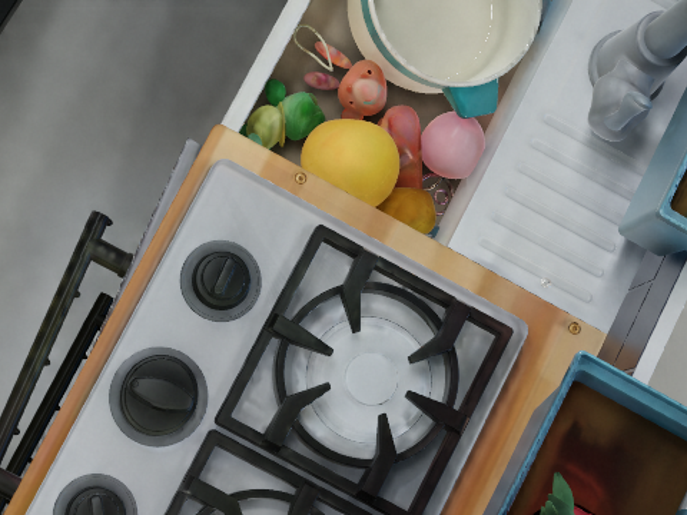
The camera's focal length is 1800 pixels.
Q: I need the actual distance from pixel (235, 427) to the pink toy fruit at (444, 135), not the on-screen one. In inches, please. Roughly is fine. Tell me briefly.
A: Roughly 10 inches.
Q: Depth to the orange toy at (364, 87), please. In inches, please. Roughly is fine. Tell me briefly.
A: The camera is 47 inches from the orange toy at (364, 87).
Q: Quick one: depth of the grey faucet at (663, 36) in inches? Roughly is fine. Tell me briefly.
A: Approximately 42 inches.
